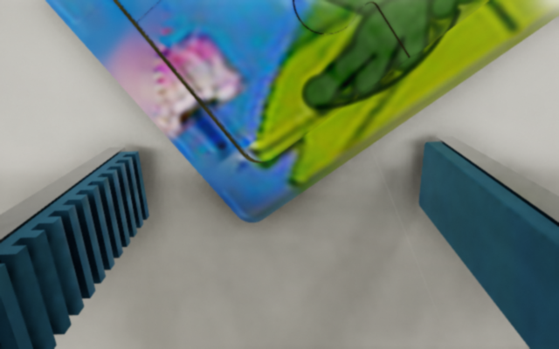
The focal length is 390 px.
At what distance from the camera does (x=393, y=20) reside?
0.267 feet

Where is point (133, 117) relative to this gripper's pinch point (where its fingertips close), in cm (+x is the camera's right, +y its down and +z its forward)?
(-3.6, -1.5, 0.5)

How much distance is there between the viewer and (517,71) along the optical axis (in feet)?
0.29

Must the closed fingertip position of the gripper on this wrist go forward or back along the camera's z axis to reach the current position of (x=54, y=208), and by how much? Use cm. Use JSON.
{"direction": "back", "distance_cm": 3.1}

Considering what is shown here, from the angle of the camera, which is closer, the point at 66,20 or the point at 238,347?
the point at 66,20

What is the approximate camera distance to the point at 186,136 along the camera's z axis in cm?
9.1

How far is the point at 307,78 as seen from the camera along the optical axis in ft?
0.28

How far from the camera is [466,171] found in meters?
0.07

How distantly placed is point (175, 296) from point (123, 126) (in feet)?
0.17

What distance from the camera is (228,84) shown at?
0.283 ft

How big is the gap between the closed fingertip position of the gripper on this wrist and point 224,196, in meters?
0.02

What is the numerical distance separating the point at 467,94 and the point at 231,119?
0.06m

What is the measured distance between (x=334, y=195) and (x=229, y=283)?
4.0 cm

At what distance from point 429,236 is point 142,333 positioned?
8.9 cm

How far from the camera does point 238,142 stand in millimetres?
91

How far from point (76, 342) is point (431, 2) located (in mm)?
135

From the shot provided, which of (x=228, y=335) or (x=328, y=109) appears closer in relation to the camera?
(x=328, y=109)

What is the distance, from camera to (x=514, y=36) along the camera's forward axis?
8.2cm

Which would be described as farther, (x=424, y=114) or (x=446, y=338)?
(x=446, y=338)

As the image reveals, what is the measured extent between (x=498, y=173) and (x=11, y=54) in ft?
0.35

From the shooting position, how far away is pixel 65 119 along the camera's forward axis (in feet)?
0.31

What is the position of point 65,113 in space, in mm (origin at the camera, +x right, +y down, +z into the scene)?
(-52, -15, 94)

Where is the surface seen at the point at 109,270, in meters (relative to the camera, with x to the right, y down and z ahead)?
(-0.048, 0.028, 0.110)

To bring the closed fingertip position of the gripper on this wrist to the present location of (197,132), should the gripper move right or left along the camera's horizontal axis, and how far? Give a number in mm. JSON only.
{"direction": "left", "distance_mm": 19}

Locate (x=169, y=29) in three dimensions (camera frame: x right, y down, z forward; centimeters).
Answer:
(-2.3, -3.1, 8.2)
